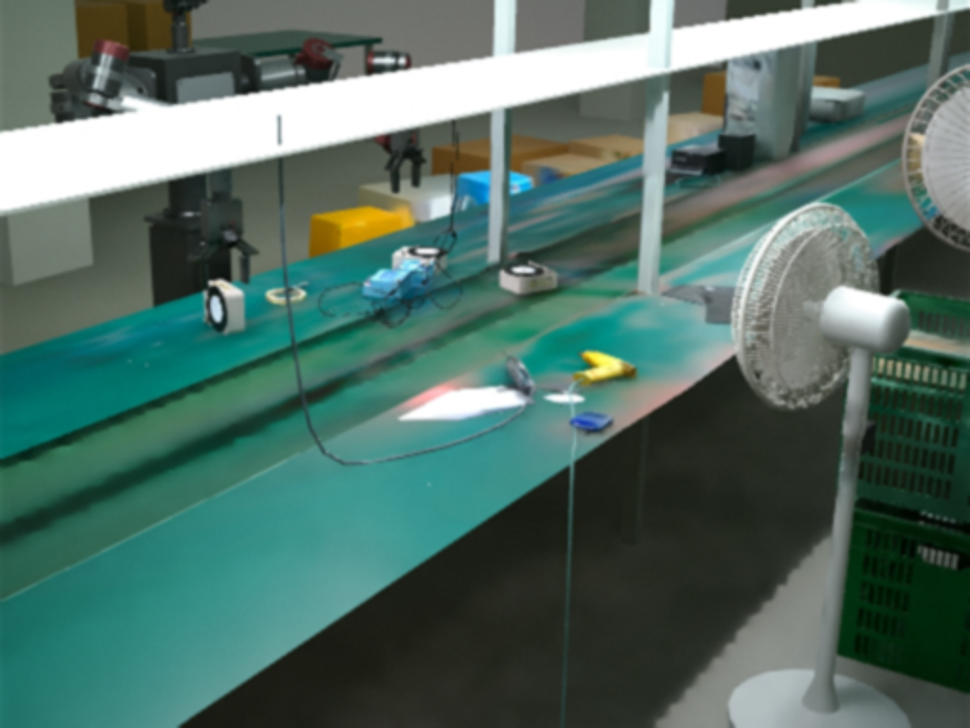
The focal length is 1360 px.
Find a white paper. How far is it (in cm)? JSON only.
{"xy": [497, 400], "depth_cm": 266.8}
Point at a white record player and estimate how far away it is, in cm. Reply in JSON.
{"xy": [220, 294], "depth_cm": 297.2}
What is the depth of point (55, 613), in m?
1.85
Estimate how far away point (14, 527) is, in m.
2.11
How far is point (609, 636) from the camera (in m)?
3.20
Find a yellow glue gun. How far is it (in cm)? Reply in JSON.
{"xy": [605, 366], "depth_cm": 280.9}
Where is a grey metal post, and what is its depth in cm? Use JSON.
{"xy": [497, 182], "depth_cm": 357.5}
